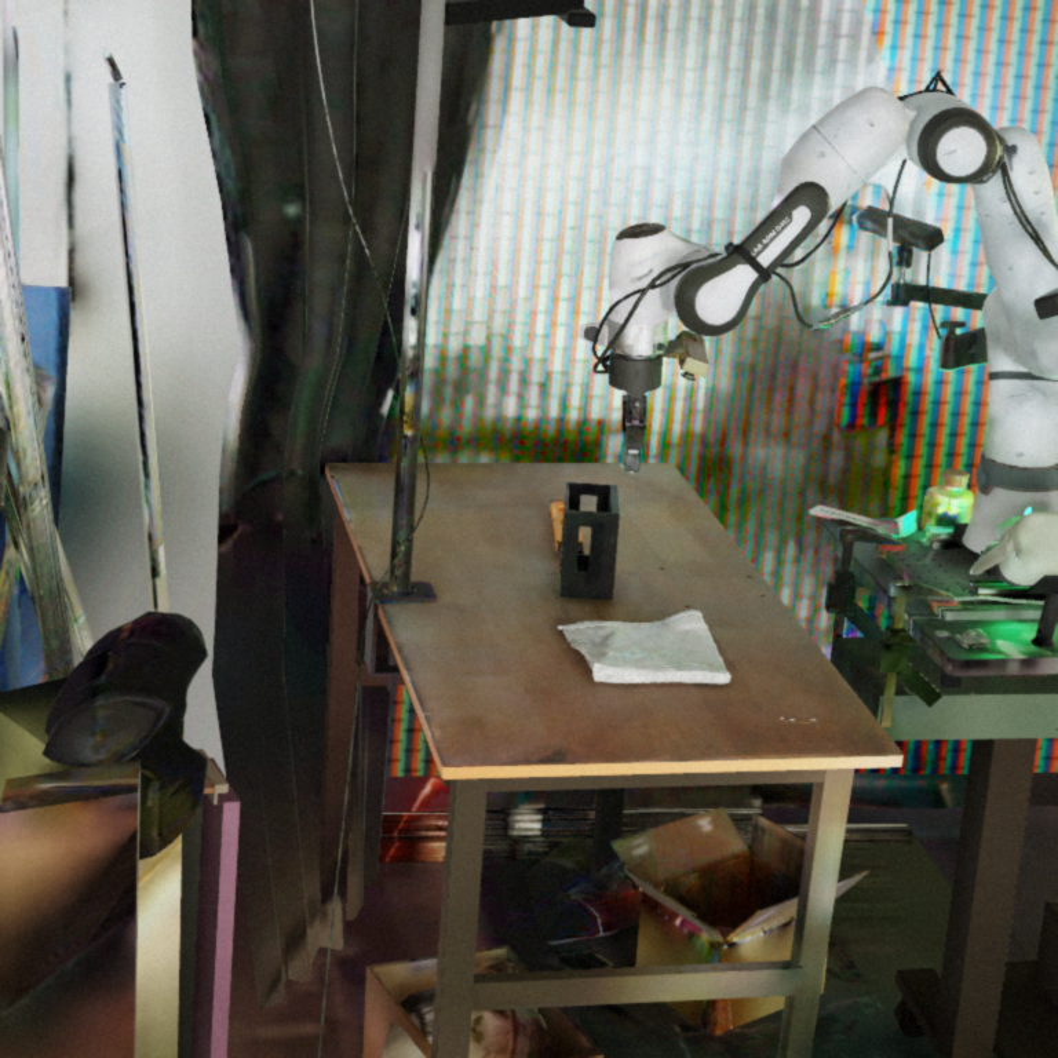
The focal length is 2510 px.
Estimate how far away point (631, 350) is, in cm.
353.7
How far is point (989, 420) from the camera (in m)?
3.677
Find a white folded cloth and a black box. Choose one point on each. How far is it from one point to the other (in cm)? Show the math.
White folded cloth: pixel (648, 645), depth ~ 346.8 cm
Black box: pixel (588, 580), depth ~ 364.7 cm
Gap across the image ~ 11.6 cm
Depth gap = 364.7 - 346.8 = 17.9 cm
Total distance = sqrt(gap across the image**2 + depth gap**2) = sqrt(11.6**2 + 17.9**2) = 21.3 cm
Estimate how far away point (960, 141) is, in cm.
341.0
